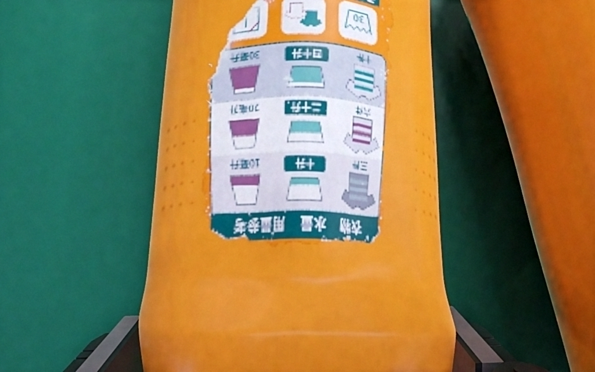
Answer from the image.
Query: How far is the spot at (96, 314) from the fingertips, broken down into sideways, up-down and forward-back in centimeters?
Result: left: 6.8 cm, up: 0.0 cm, forward: 1.5 cm
Query: Next target the spot at (46, 282): what gripper-frame move gets the fingertips there in centimeters?
Result: left: 8.8 cm, up: 1.0 cm, forward: 2.0 cm
Query: lateral/vertical alignment correction for the spot at (454, 240)
I need it in centimeters.
Result: right: 6.2 cm, up: 2.3 cm
Query: Robot, how far forward along the gripper's pointing direction is the spot at (454, 240) from your fingertips in centimeters?
Result: 2.7 cm
